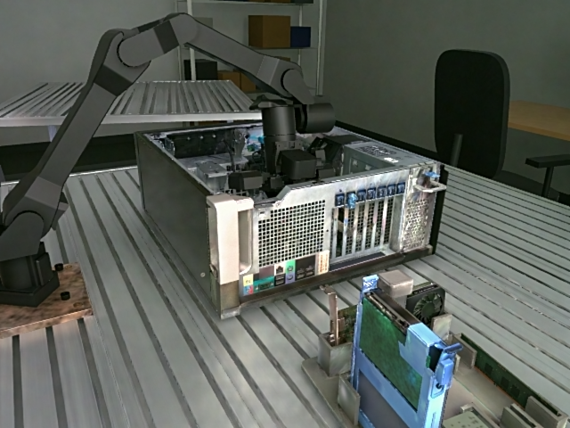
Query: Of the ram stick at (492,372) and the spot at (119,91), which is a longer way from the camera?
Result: the spot at (119,91)
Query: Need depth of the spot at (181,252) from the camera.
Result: approximately 786 mm
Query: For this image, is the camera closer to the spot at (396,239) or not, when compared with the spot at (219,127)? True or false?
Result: true
